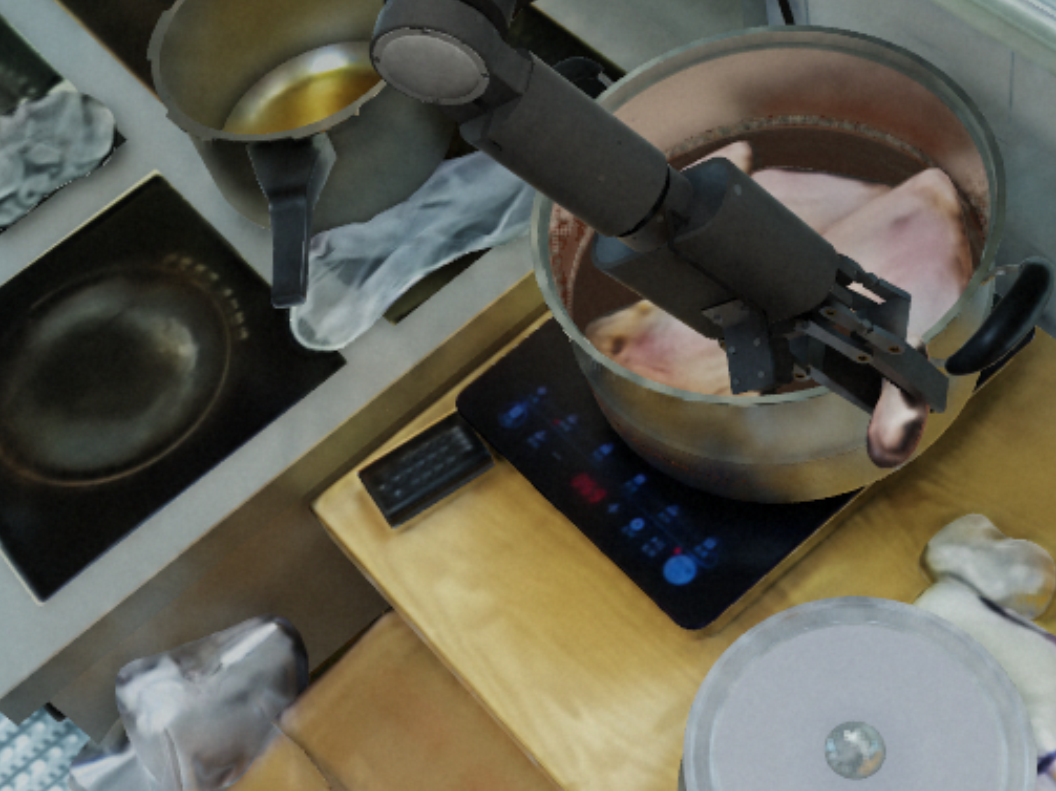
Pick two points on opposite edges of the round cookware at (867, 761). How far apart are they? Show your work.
True size: about 22.3 cm
Edges: (682, 761), (1037, 761)
Size in the image = 1037 - 682 = 355 px
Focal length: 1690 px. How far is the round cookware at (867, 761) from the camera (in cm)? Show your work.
Distance from the camera = focal length * true size / size in the image = 1690 * 22.3 / 355 = 106.2 cm
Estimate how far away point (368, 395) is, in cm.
133.1
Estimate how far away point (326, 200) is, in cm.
137.9
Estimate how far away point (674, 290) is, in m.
0.826
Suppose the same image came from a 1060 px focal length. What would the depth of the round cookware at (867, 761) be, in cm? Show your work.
Distance from the camera = focal length * true size / size in the image = 1060 * 22.3 / 355 = 66.6 cm
